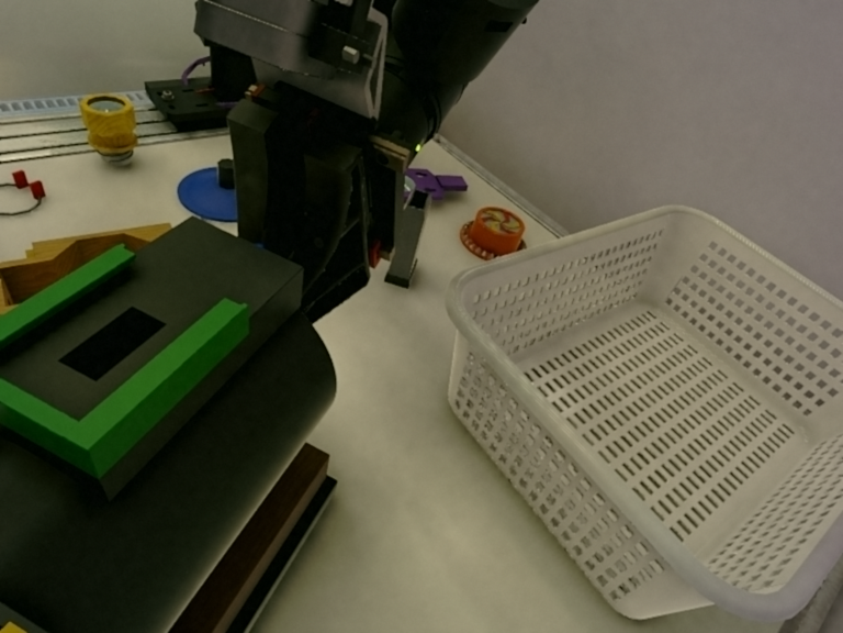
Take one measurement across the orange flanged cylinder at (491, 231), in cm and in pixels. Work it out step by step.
True size ≈ 7.3 cm
Edges: (462, 241), (523, 222)
Apparent size = √((523 − 462)² + (241 − 222)²) = 64 px
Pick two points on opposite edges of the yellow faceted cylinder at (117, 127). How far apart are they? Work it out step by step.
True size ≈ 5.1 cm
Edges: (87, 134), (136, 123)
Apparent size = √((136 − 87)² + (134 − 123)²) = 50 px
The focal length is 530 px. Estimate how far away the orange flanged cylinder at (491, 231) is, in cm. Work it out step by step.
Depth = focal length × true size ÷ apparent size = 530 × 7.3 ÷ 64 = 60.5 cm
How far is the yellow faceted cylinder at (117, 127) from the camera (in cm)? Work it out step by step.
Depth = focal length × true size ÷ apparent size = 530 × 5.1 ÷ 50 = 54.1 cm
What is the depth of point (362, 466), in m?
0.379
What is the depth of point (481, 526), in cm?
36.6
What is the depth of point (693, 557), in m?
0.255
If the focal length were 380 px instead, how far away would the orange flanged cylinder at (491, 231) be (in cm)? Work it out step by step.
Depth = focal length × true size ÷ apparent size = 380 × 7.3 ÷ 64 = 43.3 cm
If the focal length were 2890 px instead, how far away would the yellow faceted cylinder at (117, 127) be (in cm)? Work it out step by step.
Depth = focal length × true size ÷ apparent size = 2890 × 5.1 ÷ 50 = 294.8 cm
